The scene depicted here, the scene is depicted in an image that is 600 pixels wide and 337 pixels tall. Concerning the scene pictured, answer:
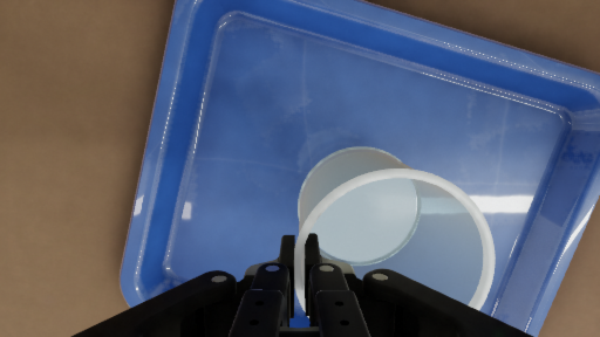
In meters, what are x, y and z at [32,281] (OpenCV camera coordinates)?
(-0.218, 0.092, 0.304)

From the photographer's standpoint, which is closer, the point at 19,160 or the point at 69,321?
the point at 19,160

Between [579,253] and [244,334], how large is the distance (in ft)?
1.086

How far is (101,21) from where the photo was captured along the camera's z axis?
268mm

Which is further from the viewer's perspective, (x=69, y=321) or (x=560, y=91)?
(x=69, y=321)

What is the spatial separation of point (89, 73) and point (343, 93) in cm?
18.8

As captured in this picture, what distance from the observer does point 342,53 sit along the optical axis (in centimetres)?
27.2

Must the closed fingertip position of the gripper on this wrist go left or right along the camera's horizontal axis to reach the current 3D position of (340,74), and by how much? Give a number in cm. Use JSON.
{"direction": "right", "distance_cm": 3.0}

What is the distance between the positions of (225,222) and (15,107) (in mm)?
178

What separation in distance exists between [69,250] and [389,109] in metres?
0.277

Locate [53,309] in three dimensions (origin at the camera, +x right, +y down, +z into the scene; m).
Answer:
(-0.205, 0.117, 0.310)

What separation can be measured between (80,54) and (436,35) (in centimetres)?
25.2

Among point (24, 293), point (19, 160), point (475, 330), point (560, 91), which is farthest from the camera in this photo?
point (24, 293)

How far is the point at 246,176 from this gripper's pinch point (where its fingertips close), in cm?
12.0

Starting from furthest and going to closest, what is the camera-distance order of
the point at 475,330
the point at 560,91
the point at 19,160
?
1. the point at 19,160
2. the point at 560,91
3. the point at 475,330

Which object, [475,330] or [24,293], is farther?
[24,293]

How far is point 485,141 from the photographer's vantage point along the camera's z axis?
0.941 feet

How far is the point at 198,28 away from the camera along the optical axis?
25.1 cm

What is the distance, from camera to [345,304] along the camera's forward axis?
0.104 meters

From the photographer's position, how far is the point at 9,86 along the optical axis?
0.902 feet

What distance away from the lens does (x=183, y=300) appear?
0.379ft

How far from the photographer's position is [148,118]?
0.282 meters

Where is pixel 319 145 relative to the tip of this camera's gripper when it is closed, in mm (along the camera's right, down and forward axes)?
(15, -58, 104)

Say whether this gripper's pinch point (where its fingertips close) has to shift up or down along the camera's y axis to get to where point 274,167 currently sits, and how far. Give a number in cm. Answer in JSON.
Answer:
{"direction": "up", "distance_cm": 4.1}

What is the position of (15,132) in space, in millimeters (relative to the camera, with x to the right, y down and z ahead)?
(-214, -27, 281)

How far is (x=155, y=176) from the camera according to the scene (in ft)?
0.858

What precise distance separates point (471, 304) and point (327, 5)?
0.632 ft
